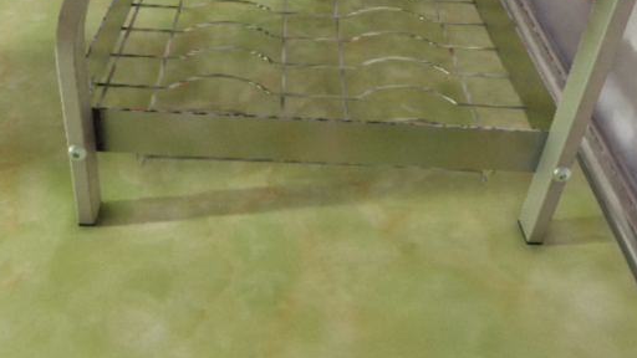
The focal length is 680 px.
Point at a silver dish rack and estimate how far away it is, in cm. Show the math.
Pixel: (604, 36)
Endpoints: (56, 44), (619, 44)
Size in pixels = 619 - 56 = 563 px
Real size ≈ 26.6 cm
Distance from the camera = focal length · real size / size in pixels = 680 · 26.6 / 563 = 32.1 cm
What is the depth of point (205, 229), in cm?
40.1
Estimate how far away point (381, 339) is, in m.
0.35
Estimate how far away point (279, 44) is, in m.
0.58
